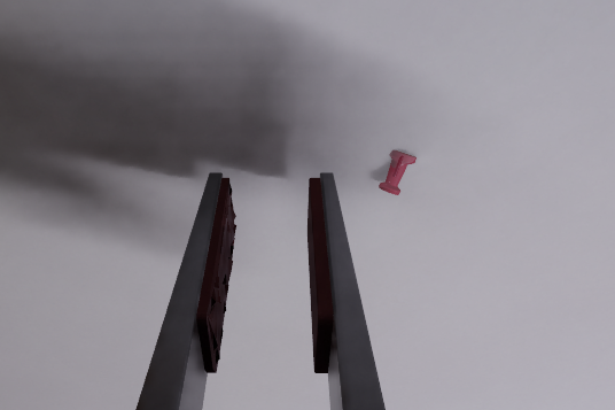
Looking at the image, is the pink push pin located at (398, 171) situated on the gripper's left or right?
The answer is right.

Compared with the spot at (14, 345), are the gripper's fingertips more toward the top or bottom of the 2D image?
The gripper's fingertips are closer to the top edge than the spot at (14, 345).

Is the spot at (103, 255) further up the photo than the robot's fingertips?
No.

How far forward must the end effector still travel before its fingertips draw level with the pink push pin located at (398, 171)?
About 0.016 m.

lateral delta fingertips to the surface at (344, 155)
Maybe 0.023 m to the right.

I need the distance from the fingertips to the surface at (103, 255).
Around 0.089 m, I'd say.

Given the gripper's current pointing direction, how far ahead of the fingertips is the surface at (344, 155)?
Approximately 0.020 m.

